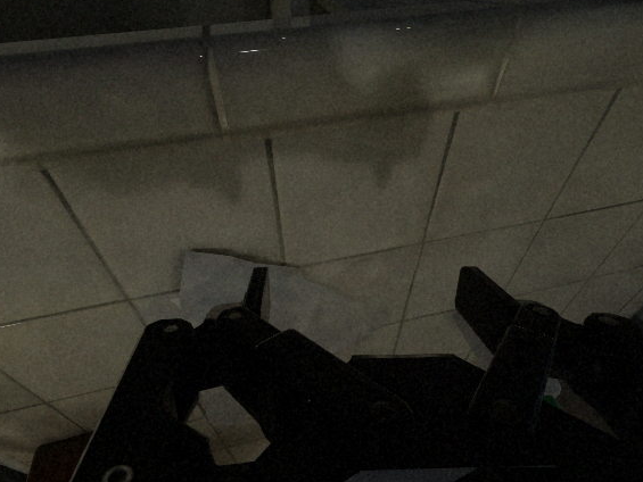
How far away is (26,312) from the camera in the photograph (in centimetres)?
22.8

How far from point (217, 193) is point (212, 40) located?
8.0 cm

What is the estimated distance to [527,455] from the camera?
6.9 cm

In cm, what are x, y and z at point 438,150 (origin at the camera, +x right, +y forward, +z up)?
(7.3, 22.4, 5.7)

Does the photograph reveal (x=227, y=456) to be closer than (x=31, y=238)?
No

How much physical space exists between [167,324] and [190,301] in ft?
0.442

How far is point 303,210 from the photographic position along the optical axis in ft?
0.752

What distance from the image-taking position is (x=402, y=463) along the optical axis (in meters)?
0.066

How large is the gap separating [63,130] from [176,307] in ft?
0.468

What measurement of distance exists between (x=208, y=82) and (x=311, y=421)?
14.9cm

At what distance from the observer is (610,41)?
0.201 metres

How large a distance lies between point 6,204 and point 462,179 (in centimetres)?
26.7

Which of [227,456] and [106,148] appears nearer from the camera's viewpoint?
[106,148]

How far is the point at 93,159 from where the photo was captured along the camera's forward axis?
0.174m

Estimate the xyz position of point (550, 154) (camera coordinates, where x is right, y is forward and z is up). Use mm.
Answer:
(159, 251, 60)

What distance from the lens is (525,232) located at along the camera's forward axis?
306 millimetres

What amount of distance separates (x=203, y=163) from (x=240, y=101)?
3.9 cm

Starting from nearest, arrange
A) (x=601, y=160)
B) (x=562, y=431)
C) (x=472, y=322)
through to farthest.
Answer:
1. (x=562, y=431)
2. (x=472, y=322)
3. (x=601, y=160)

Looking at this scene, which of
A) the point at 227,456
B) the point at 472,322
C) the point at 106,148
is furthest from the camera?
the point at 227,456

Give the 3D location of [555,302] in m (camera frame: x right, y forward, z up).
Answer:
(0.274, 0.418, -0.073)

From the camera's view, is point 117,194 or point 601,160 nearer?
point 117,194

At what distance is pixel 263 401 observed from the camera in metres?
0.098

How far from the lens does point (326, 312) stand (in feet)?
0.995
